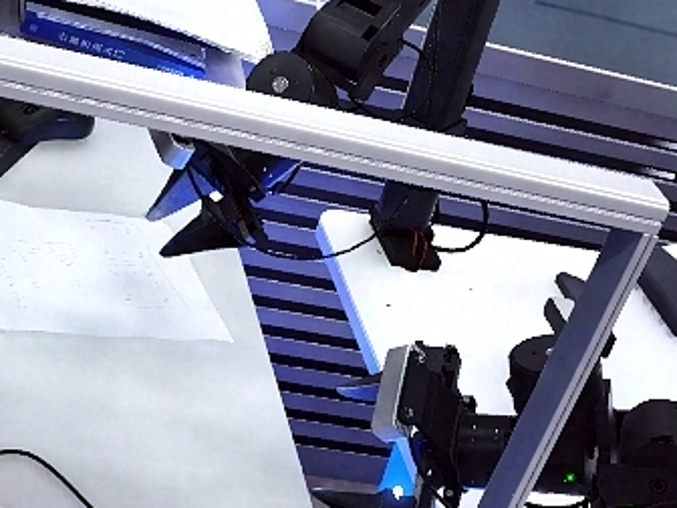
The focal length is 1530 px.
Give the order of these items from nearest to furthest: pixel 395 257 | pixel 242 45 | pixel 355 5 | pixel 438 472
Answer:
pixel 438 472 → pixel 355 5 → pixel 395 257 → pixel 242 45

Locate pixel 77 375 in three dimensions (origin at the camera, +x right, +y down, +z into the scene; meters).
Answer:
(-0.224, 0.105, 1.305)

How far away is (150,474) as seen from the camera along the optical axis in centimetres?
122.4

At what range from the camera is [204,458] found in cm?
126.7

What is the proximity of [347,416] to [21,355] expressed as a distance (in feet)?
4.220

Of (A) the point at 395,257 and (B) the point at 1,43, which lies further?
(A) the point at 395,257

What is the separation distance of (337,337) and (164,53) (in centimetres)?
77.8

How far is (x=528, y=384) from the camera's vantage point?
1102 mm

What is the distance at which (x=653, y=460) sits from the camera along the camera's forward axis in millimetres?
1105

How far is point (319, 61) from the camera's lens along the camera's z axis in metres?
1.324

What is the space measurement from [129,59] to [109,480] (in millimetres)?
714

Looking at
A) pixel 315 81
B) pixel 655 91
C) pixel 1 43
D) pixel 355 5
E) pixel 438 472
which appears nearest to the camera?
pixel 1 43

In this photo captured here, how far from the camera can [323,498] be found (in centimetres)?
119.2

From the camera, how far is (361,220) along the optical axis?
1730 mm

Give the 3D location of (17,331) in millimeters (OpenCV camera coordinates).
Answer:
(-282, 68, 1331)

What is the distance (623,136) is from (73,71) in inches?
68.68

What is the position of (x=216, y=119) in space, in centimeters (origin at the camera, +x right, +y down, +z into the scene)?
(-6.0, -6.6, 74.9)

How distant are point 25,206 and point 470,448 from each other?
0.577m

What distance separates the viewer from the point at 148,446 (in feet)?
4.116

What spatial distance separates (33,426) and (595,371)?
44.7 centimetres

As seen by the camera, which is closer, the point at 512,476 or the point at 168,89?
the point at 168,89

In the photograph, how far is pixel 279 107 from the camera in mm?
770

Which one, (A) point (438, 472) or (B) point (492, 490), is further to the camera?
(A) point (438, 472)
